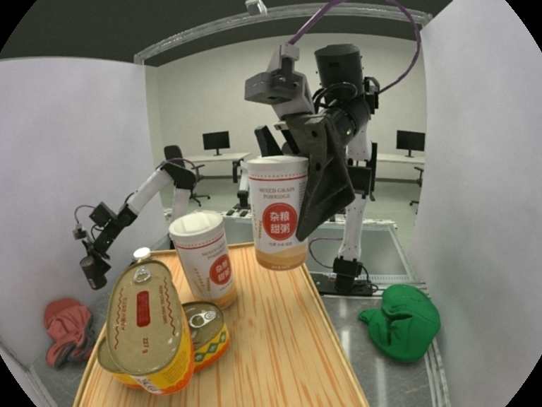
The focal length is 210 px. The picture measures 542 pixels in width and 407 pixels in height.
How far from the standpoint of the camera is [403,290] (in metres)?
0.543

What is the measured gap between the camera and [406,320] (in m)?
0.385

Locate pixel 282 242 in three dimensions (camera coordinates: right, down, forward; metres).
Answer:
(0.012, 0.040, 0.218)

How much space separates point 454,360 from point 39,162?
136.3cm

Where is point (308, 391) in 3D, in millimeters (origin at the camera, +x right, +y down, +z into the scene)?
(35, 174, 141)

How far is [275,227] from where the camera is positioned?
0.700 feet

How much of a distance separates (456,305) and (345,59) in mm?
631

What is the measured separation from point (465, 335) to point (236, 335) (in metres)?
0.553

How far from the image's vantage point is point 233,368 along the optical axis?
0.172 meters

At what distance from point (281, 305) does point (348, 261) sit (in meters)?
0.366

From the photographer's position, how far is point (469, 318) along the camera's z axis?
11.94 inches

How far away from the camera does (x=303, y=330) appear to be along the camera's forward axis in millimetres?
215

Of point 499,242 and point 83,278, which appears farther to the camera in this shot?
point 83,278

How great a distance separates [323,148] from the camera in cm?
18.4

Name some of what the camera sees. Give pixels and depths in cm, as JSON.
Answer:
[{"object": "oval canned food", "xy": [135, 327], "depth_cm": 12.8}, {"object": "red cloth", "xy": [77, 347], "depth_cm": 33.5}, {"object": "green cloth", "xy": [413, 323], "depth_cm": 37.5}]

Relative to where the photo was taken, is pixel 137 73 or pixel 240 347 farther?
pixel 137 73

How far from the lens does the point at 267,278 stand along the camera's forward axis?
1.020 feet

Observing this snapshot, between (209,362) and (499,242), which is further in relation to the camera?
(499,242)
